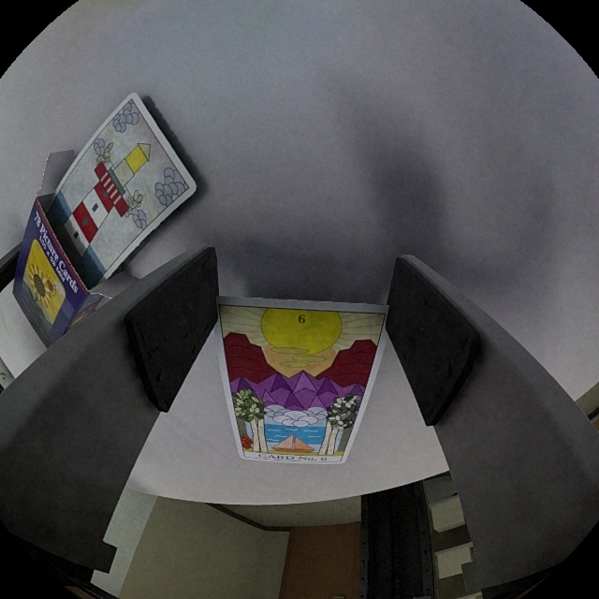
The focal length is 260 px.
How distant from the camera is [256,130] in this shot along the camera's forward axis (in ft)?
0.26

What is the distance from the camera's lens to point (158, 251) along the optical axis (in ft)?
0.35

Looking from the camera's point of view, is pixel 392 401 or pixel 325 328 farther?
pixel 392 401

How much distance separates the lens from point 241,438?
0.11 meters

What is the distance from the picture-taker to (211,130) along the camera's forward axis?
80 mm

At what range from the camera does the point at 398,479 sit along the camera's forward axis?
17.8 centimetres

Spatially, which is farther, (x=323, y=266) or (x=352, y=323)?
(x=323, y=266)

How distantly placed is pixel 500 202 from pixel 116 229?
0.16 meters

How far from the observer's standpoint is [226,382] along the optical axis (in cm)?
9.4

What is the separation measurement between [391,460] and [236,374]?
0.15m

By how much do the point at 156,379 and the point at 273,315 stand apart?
0.142 ft

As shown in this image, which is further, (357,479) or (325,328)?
(357,479)

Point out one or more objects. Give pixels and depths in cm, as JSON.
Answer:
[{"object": "colourful tarot card", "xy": [289, 378], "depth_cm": 9.1}]

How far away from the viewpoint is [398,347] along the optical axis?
67 millimetres

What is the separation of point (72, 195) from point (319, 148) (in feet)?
0.38

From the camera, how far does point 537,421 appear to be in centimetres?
1.9

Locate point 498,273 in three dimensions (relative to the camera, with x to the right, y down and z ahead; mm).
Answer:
(89, -12, 91)

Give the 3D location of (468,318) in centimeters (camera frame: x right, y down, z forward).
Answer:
(3.0, 0.3, 3.9)
